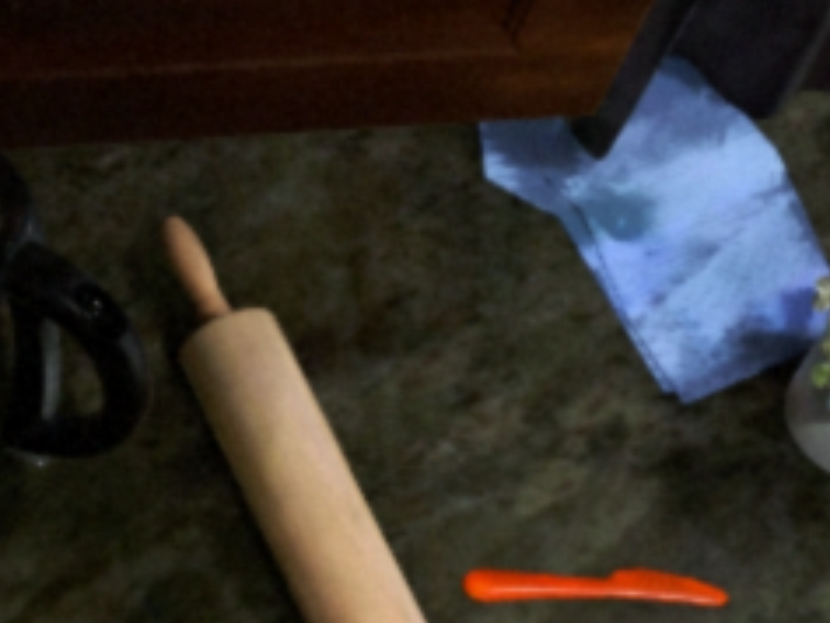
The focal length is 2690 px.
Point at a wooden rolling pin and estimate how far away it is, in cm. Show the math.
Pixel: (348, 617)
Opposite edges: (269, 545), (363, 498)
Size in the image = √((363 − 269)² + (545 − 498)²) = 105 px
True size ≈ 6.2 cm
Depth = focal length × true size / size in the image = 2690 × 6.2 / 105 = 158.8 cm
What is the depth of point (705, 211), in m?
1.846
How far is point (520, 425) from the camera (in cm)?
172.3
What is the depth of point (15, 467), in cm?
160.8
